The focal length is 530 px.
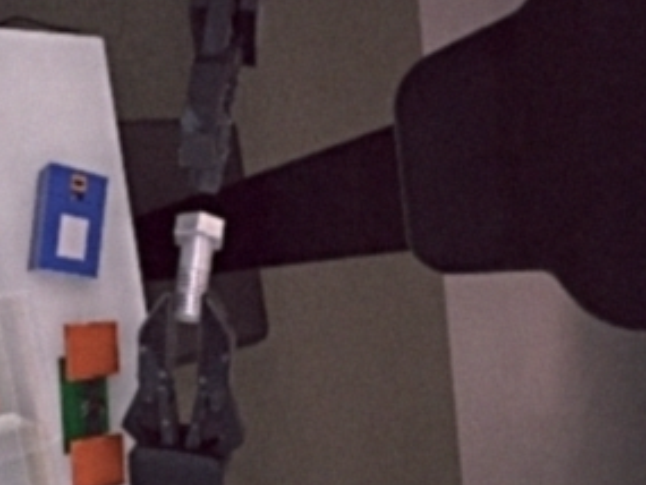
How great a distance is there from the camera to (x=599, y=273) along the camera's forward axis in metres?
0.37

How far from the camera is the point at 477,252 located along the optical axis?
0.45 metres

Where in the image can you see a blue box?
(71,216)

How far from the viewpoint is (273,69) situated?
1.80m

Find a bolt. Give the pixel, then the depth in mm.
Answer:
(189, 298), 375 mm

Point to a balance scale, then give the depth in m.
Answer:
(98, 449), 0.599 m

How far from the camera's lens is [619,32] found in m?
0.36

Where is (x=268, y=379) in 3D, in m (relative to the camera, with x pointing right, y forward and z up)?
(-0.205, 1.652, -0.442)

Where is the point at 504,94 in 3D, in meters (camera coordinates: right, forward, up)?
(0.102, 0.425, 0.090)

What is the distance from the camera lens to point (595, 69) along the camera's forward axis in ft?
1.20

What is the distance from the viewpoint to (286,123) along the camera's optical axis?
181.9cm

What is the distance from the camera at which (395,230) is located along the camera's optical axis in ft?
2.26

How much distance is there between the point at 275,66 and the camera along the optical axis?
1807 millimetres
